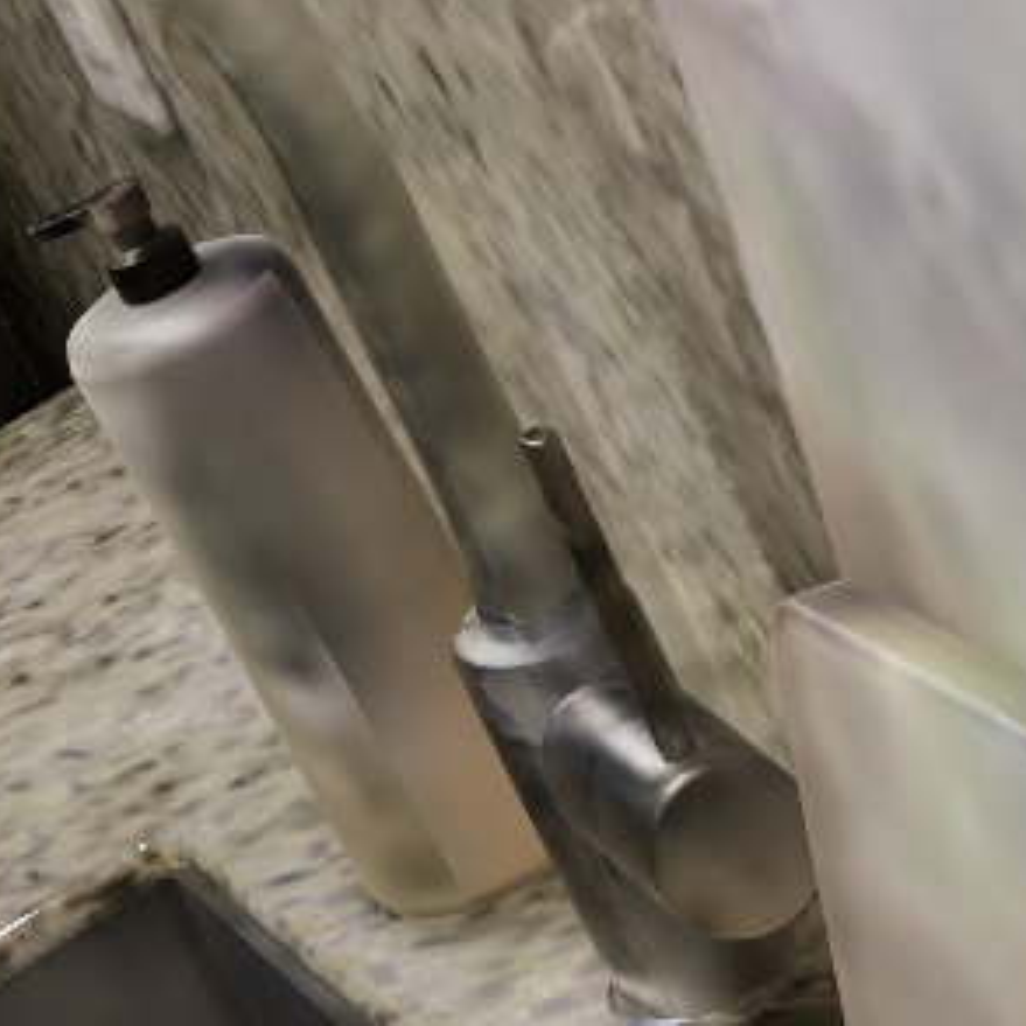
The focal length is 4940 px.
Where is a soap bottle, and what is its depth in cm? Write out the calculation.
Pixel: (208, 390)
Edges: (107, 185), (511, 892)
Span in pixels = √((511 − 107)² + (892 − 185)²) = 814 px
Actual span ≈ 21.6 cm
Distance from the camera = focal length × actual span / span in pixels = 4940 × 21.6 / 814 = 131.1 cm
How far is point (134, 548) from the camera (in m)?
1.65
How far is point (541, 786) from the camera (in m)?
1.18
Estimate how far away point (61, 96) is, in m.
1.66
